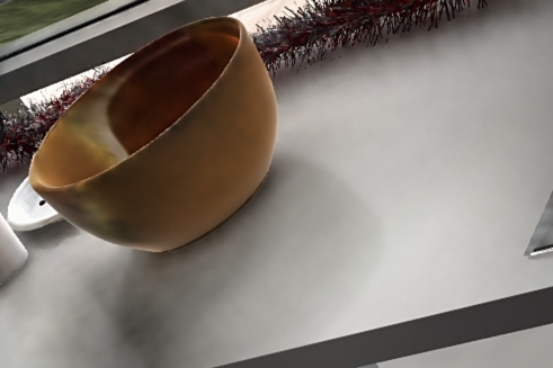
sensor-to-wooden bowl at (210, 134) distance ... 2.2 metres
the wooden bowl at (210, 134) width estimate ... 0.3 metres
